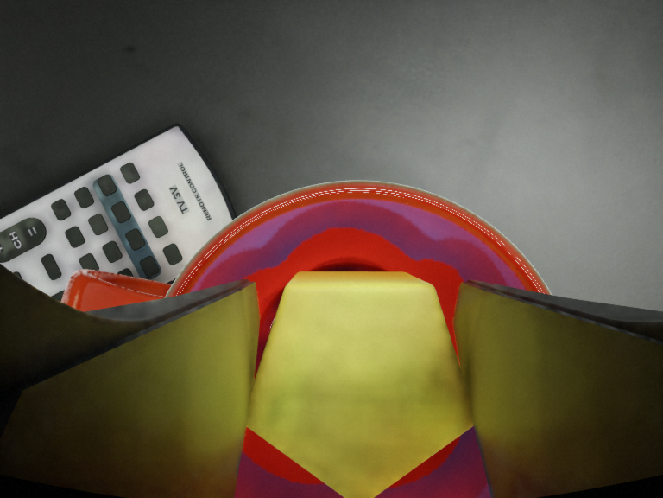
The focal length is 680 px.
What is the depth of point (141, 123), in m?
0.25
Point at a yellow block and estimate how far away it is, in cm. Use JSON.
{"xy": [389, 359], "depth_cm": 11.8}
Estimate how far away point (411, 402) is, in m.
0.12
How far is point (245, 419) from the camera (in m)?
0.12
